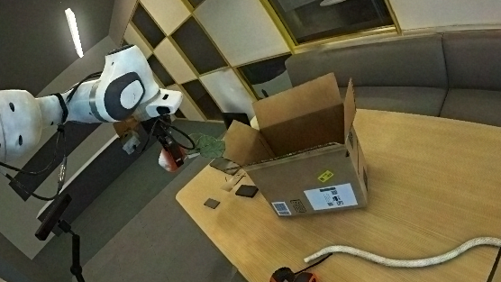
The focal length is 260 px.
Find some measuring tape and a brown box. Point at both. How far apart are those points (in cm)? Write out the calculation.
Measuring tape: at (282, 281), depth ~ 65.6 cm
Brown box: at (303, 175), depth ~ 72.7 cm
Gap in the image plane ~ 30.2 cm
Depth gap = 72.7 - 65.6 = 7.1 cm
Total distance = sqrt(gap in the image plane**2 + depth gap**2) = sqrt(30.2**2 + 7.1**2) = 31.0 cm
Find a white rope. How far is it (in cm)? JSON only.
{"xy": [353, 250], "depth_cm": 62.0}
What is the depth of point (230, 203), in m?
1.180
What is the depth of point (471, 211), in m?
0.444
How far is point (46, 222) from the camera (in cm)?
62.3
